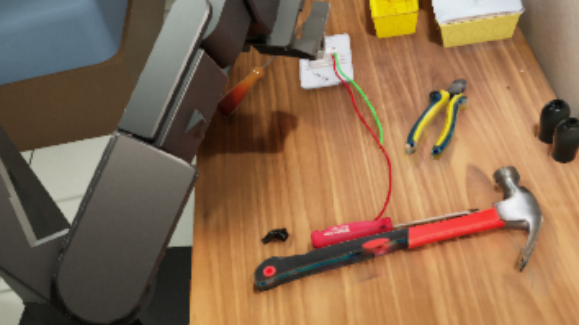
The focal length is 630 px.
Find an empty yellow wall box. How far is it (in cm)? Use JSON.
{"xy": [385, 17], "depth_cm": 98.7}
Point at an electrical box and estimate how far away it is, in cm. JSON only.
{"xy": [483, 4], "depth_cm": 92.9}
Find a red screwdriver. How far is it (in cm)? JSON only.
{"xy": [331, 235], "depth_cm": 76.9}
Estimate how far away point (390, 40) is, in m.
1.02
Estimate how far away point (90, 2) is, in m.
2.02
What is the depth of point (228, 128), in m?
0.98
